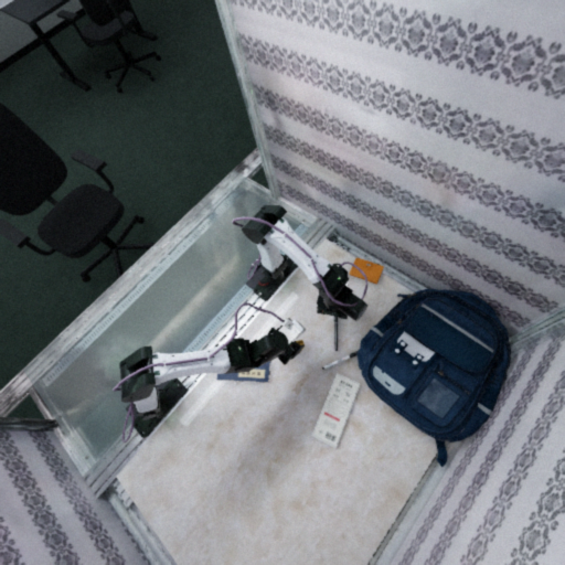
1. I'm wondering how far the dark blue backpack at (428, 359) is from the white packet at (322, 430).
38.7 centimetres.
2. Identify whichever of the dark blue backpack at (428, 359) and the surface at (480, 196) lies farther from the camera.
The dark blue backpack at (428, 359).
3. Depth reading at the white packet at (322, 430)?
96.5 centimetres.
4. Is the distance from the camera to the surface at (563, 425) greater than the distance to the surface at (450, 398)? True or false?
False.
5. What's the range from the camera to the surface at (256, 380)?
106.1 centimetres.
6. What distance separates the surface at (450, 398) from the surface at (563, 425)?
34.6 centimetres.
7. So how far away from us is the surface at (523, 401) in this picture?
75.1 centimetres.
